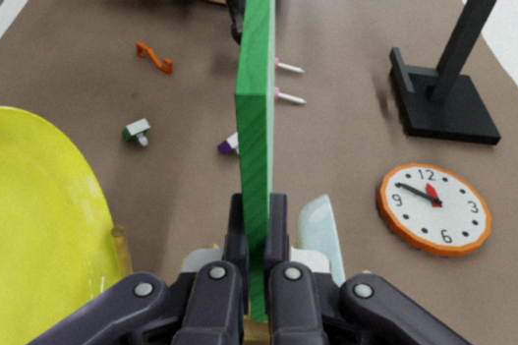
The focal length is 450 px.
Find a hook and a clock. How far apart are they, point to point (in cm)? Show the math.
Hook: at (156, 62), depth ≈ 63.5 cm
Clock: at (433, 225), depth ≈ 49.6 cm
Difference across the image ≈ 40.3 cm
Depth difference = 63.5 - 49.6 = 13.9 cm
Distance = sqrt(difference across the image^2 + depth difference^2) = sqrt(40.3^2 + 13.9^2) = 42.6 cm
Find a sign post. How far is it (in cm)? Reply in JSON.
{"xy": [457, 113], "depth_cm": 64.1}
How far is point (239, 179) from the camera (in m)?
0.519
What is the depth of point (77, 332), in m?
0.101
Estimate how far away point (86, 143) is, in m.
0.521
